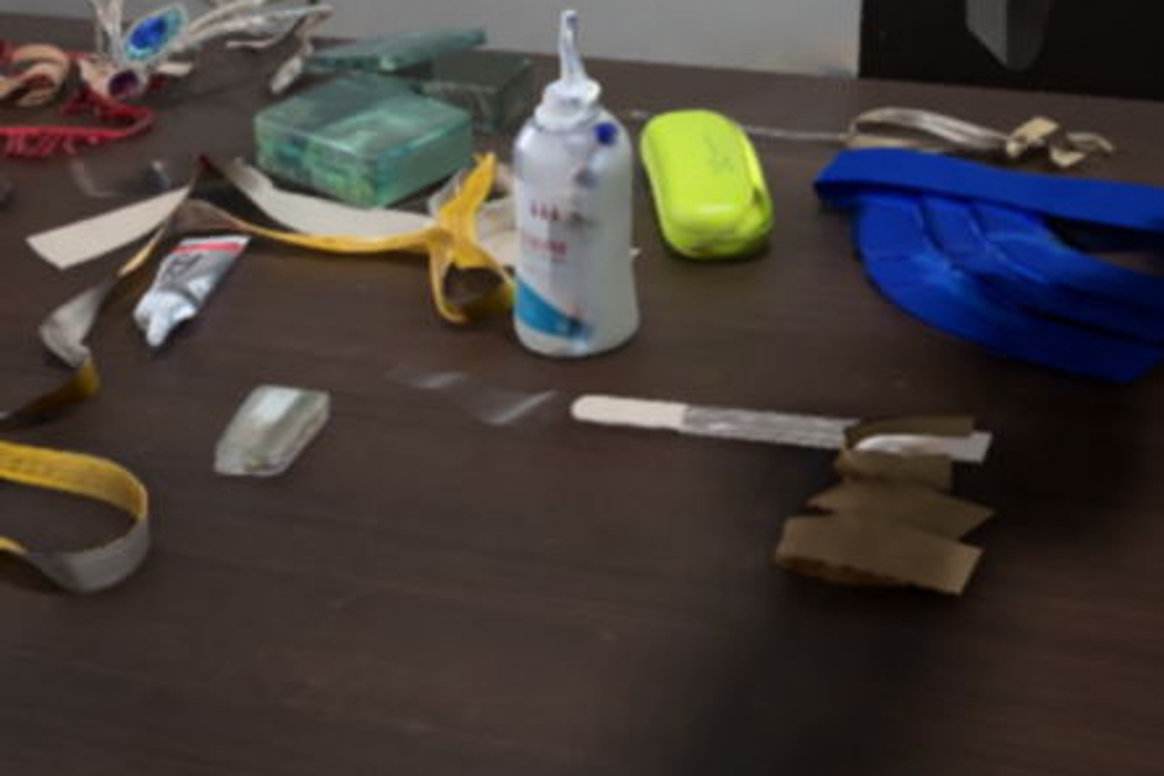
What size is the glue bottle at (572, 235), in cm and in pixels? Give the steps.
True span ≈ 11.9 cm
Endpoints: (568, 126), (578, 356)
Span in the image = √((578 - 568)² + (356 - 126)²) = 230 px
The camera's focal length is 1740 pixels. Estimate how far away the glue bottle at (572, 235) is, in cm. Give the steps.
Depth = focal length × true span / span in the image = 1740 × 11.9 / 230 = 90.0 cm
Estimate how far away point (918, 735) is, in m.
0.642
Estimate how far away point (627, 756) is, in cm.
63.3
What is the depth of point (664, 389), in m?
0.862
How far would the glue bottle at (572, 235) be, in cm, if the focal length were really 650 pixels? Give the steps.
Depth = focal length × true span / span in the image = 650 × 11.9 / 230 = 33.6 cm
